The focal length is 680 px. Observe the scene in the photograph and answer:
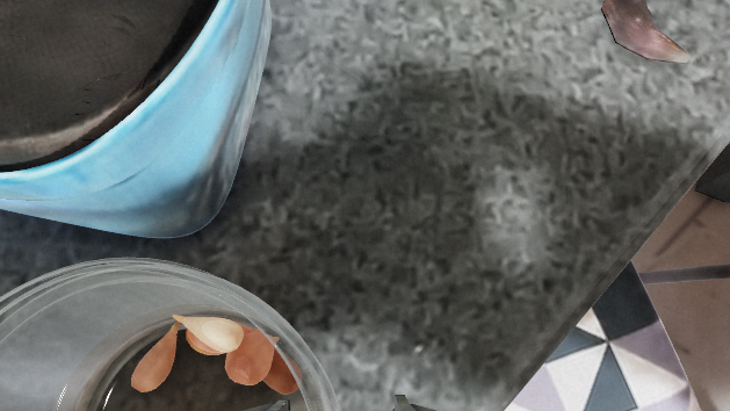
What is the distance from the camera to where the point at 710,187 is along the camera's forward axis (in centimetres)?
109.1

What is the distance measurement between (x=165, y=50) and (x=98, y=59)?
0.076 ft

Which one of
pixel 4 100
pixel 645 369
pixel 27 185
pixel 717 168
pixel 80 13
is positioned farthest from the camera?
pixel 717 168

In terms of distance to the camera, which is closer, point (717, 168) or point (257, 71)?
point (257, 71)

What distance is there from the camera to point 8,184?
171 mm

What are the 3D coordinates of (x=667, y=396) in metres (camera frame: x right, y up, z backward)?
(0.255, -0.161, -0.584)

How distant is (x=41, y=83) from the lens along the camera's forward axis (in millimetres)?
223

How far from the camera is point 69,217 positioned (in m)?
0.24

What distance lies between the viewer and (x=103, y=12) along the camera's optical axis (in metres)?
0.24

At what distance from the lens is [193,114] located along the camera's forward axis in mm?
205

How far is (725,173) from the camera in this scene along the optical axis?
40.68 inches

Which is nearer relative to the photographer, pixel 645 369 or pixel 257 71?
pixel 257 71

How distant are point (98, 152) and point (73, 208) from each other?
0.05 meters

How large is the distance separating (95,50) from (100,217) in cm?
5.8

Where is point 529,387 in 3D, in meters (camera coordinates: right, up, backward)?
(0.137, -0.151, -0.574)

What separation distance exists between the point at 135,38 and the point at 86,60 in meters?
0.02

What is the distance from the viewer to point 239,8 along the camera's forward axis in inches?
8.01

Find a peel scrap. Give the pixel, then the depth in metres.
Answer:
(637, 40), 0.307 metres
